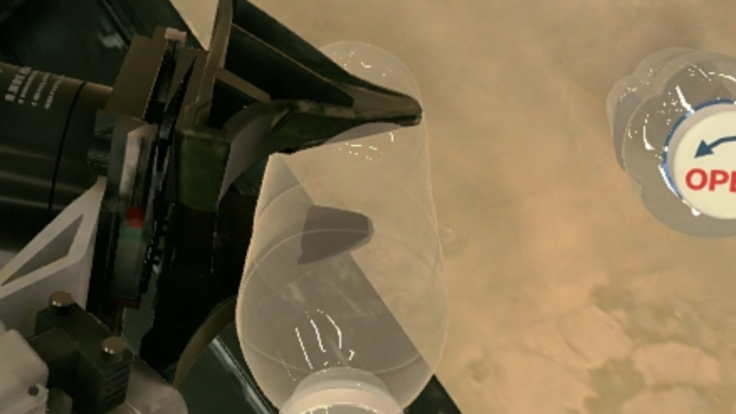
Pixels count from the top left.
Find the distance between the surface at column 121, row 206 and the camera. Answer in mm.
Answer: 219 mm
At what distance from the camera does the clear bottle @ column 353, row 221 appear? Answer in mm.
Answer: 230 mm
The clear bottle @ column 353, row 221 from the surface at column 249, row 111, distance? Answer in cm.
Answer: 4.2 cm
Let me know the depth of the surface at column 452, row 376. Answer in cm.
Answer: 44.2 cm
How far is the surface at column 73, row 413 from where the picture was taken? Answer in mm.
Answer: 180 mm
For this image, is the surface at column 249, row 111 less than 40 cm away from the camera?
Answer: Yes
